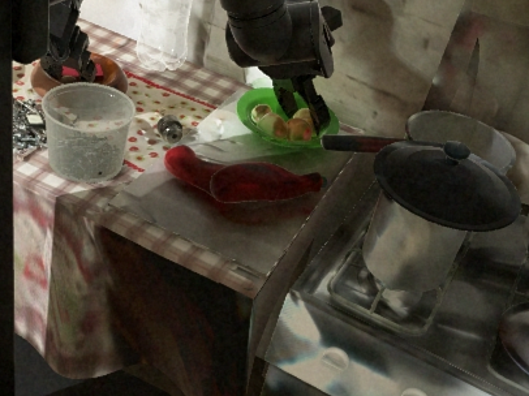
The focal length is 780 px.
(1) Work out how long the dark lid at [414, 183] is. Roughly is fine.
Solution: 0.21 m
